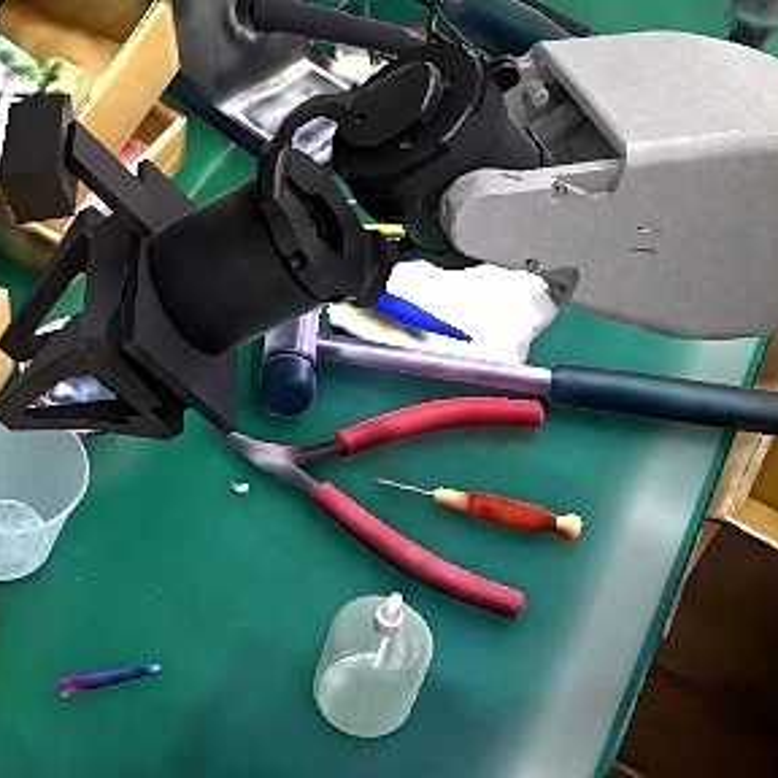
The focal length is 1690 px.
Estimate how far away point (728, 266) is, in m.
0.62
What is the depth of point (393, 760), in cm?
74.7
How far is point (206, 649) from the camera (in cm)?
77.4
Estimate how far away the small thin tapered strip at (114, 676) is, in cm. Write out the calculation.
True span ≈ 4.6 cm
Endpoints: (59, 688), (158, 668)
Span in pixels = √((158 − 59)² + (688 − 668)²) = 101 px
Depth = focal length × true span / span in pixels = 1690 × 4.6 / 101 = 77.0 cm
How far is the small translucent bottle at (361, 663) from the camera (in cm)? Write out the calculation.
True span ≈ 4.4 cm
Endpoints: (324, 651), (421, 683)
Span in pixels = √((421 − 324)² + (683 − 651)²) = 102 px
Depth = focal length × true span / span in pixels = 1690 × 4.4 / 102 = 72.9 cm
